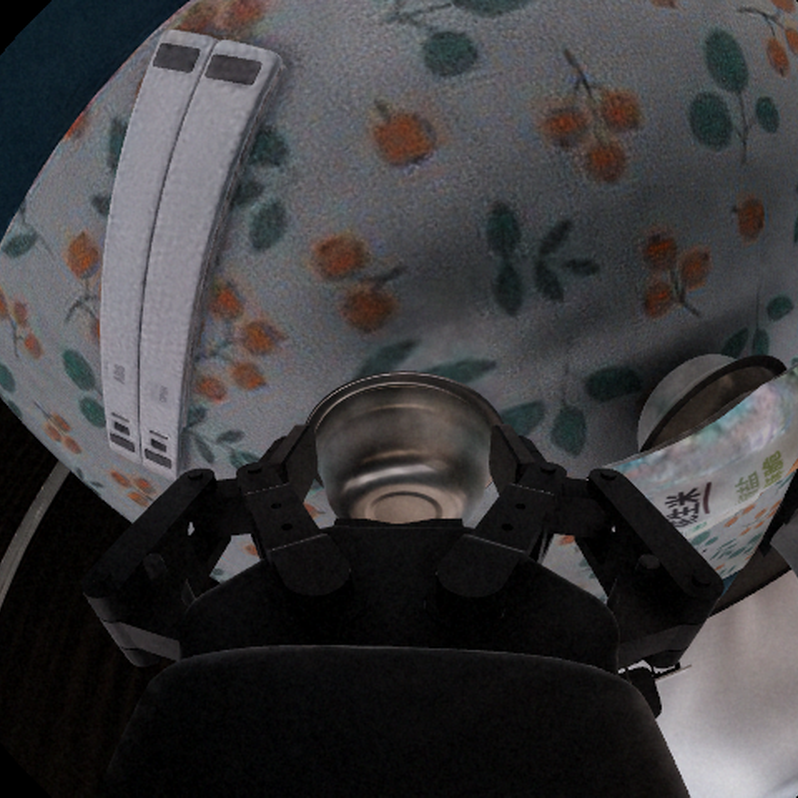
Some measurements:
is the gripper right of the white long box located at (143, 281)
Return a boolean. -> true
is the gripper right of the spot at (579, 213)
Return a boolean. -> false
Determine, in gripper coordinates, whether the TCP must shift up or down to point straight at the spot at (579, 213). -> up
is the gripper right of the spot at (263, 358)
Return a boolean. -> true
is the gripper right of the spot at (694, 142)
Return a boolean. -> false
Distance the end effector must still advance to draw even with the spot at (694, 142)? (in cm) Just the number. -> 0.6
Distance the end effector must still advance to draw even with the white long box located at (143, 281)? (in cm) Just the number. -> 1.6
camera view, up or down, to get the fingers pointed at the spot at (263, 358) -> up
